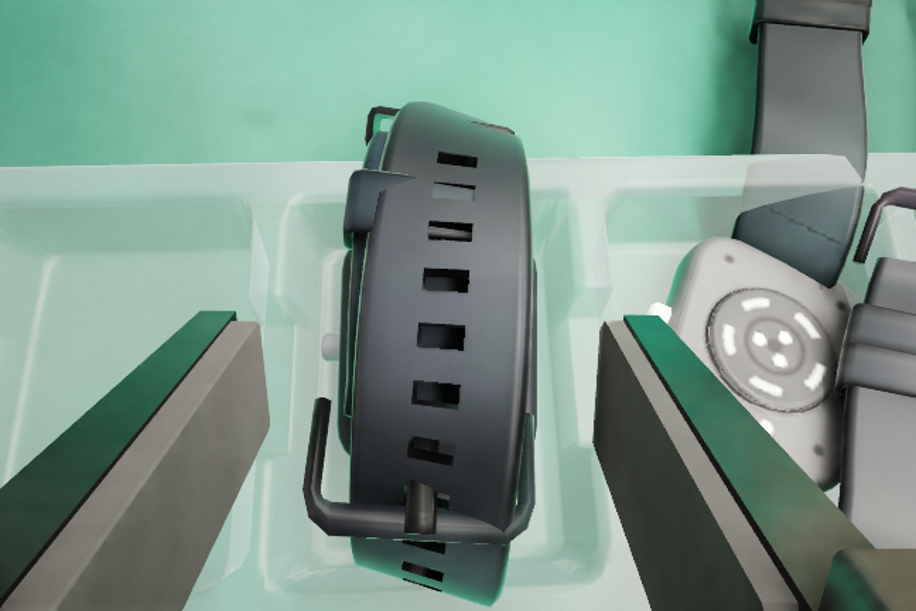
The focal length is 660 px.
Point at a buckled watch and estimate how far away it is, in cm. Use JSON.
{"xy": [457, 371], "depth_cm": 7.3}
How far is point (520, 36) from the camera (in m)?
0.16
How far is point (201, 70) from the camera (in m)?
0.15
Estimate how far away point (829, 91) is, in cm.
12.9
